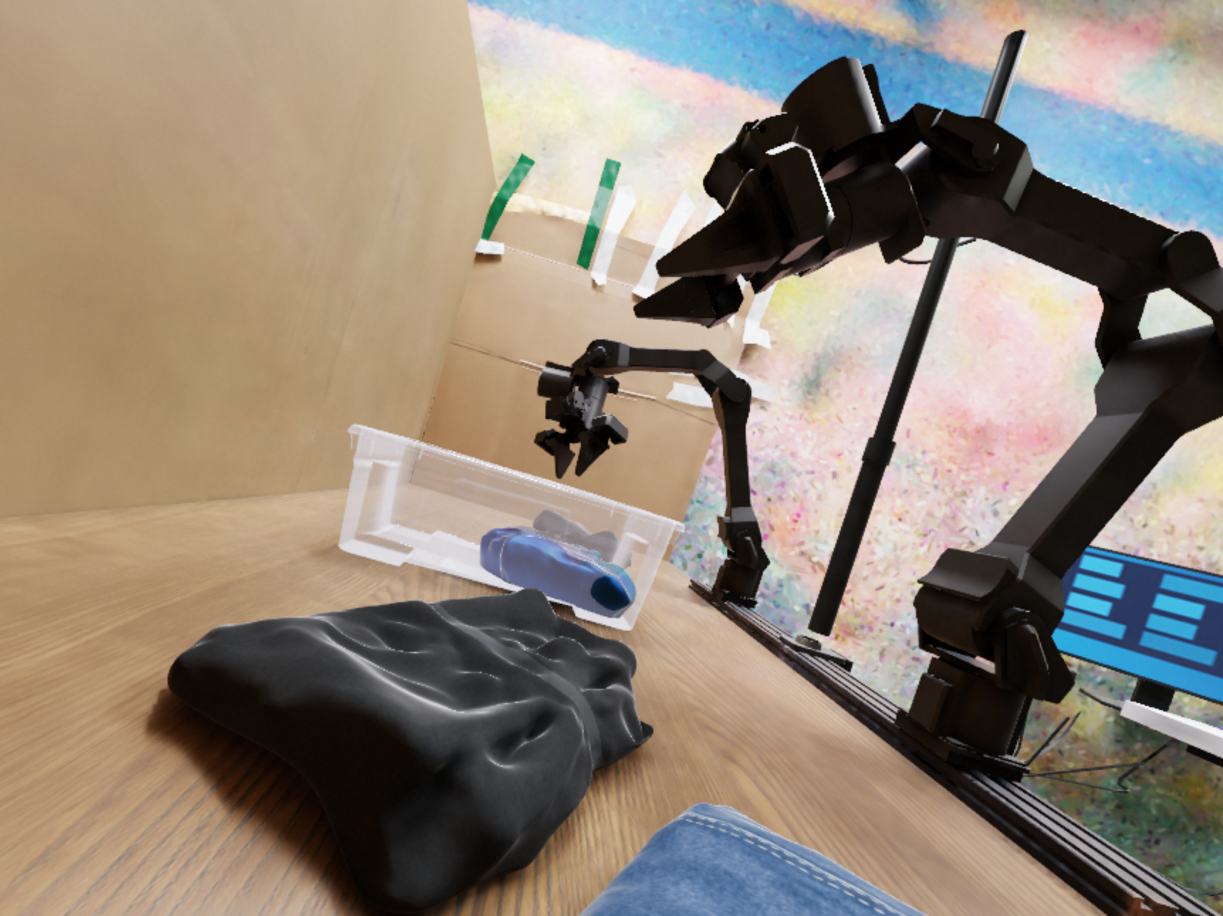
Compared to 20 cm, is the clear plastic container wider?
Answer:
No
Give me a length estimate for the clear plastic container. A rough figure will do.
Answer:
35 cm
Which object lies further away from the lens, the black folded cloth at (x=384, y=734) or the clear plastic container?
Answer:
The clear plastic container
